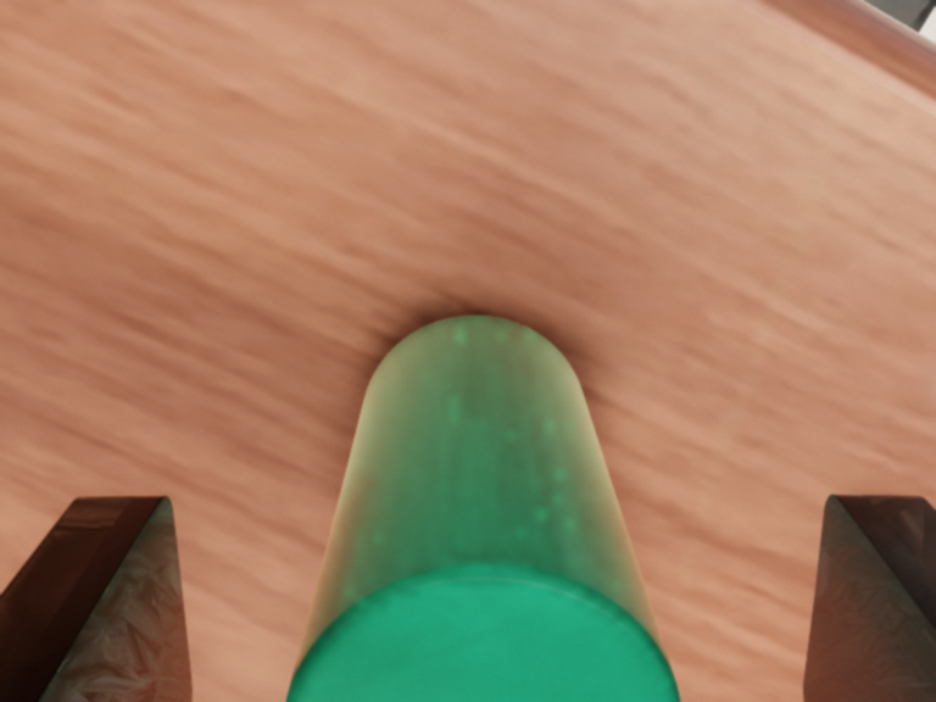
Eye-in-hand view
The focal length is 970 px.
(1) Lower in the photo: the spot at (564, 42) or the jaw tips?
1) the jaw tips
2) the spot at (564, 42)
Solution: 1) the jaw tips
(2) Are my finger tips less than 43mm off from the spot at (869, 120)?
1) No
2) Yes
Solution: 1) No
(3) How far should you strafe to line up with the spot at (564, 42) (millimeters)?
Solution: Right: 9mm.
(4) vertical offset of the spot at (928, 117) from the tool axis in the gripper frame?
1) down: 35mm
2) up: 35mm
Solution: 2) up: 35mm
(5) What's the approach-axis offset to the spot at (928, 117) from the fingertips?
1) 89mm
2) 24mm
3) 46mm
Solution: 3) 46mm
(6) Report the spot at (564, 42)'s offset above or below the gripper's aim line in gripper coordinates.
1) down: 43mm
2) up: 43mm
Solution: 2) up: 43mm
